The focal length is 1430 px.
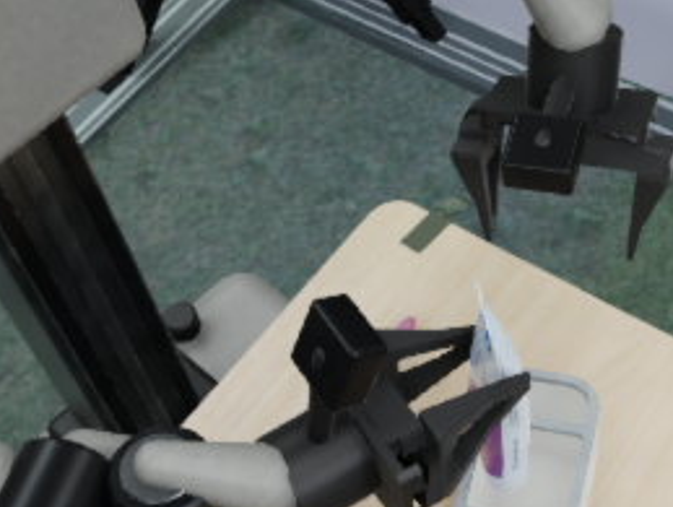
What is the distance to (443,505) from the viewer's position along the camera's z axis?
1.04m

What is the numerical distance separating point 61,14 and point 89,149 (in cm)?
123.8

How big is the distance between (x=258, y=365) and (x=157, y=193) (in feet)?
3.10

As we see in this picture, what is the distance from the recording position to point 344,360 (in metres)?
0.68

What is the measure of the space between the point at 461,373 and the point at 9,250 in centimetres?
37.4

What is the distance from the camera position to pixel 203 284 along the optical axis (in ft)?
6.37

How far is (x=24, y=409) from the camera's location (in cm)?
186.9

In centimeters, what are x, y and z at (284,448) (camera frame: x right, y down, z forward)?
(-2.7, 10.1, 74.0)

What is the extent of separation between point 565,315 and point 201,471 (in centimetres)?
47.2

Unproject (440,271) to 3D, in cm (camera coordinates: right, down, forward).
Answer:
(8.5, 1.5, 116.7)

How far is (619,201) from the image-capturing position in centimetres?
191.3

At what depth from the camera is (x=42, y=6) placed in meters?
0.88

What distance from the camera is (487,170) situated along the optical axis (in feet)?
3.08

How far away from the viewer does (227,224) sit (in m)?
2.00

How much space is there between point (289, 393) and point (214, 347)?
520mm

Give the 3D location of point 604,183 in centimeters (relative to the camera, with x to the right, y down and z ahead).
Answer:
(36.3, -9.5, 193.5)

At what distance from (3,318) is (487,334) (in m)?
1.32

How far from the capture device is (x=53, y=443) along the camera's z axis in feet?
2.46
